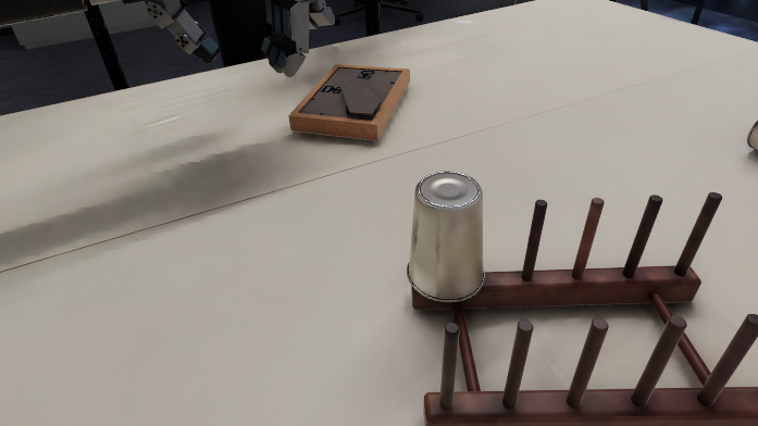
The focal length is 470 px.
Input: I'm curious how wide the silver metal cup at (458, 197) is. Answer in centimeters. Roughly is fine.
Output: 5
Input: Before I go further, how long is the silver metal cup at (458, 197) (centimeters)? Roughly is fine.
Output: 10
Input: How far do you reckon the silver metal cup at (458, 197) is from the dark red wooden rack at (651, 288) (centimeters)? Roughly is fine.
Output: 17
